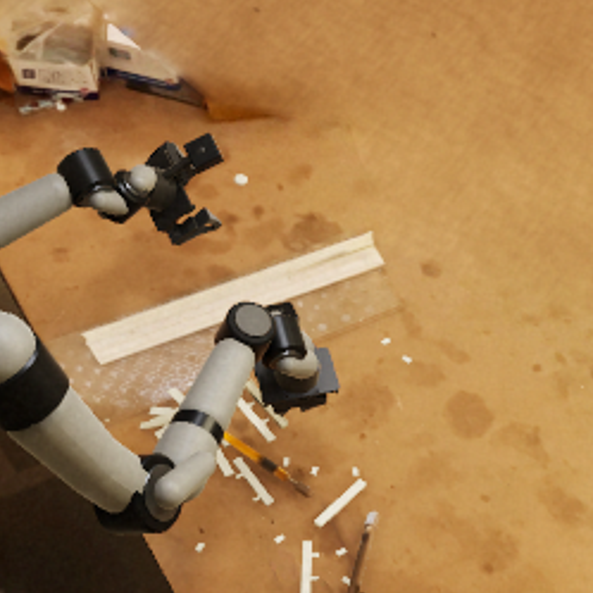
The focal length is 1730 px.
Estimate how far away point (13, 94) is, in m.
2.72
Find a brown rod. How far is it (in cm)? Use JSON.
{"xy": [358, 563], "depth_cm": 224.1}
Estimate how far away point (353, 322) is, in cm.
251.4
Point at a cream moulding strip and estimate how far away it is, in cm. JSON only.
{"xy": [358, 260], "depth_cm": 258.5}
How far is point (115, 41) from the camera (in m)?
2.83
